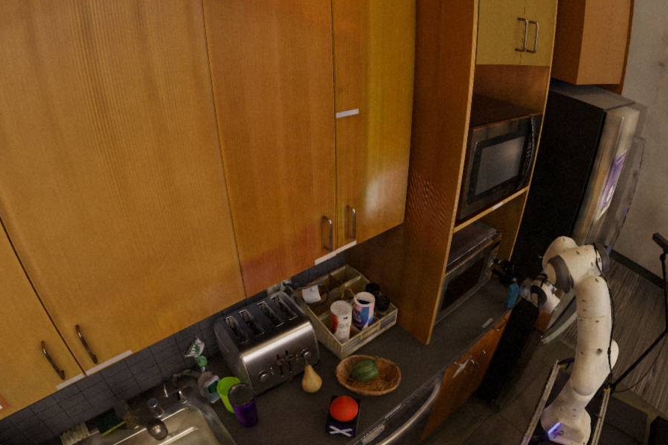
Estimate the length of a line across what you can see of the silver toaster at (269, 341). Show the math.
Actual size: about 33.9 cm
Endpoints: (226, 363), (312, 321)
Size in the image = sqrt((312 - 226)^2 + (363 - 321)^2) = 96 px
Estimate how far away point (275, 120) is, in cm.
79.2
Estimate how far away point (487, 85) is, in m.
1.330
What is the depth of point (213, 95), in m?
0.681
